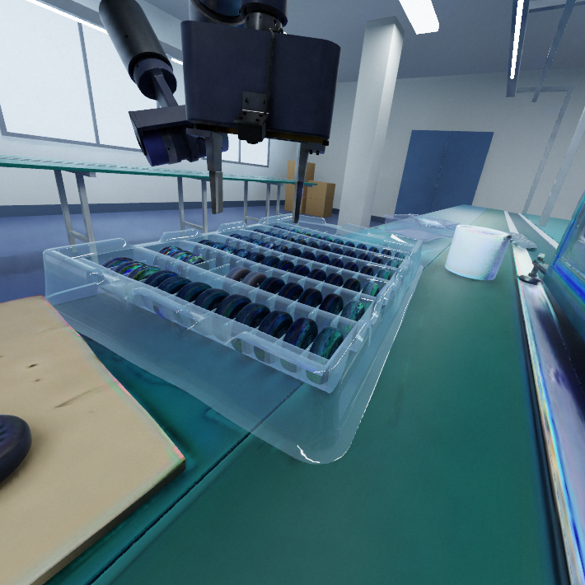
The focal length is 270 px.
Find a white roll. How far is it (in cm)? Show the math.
Position in the image: (475, 250)
Opposite edges: (470, 278), (485, 227)
Size in the image = √((485 - 470)² + (278 - 227)²) = 53 px
True size ≈ 11.0 cm
Distance from the camera = focal length · true size / size in the image = 270 · 11.0 / 53 = 56.0 cm
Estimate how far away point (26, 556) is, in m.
0.105
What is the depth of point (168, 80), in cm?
50.6
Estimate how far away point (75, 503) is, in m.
0.122
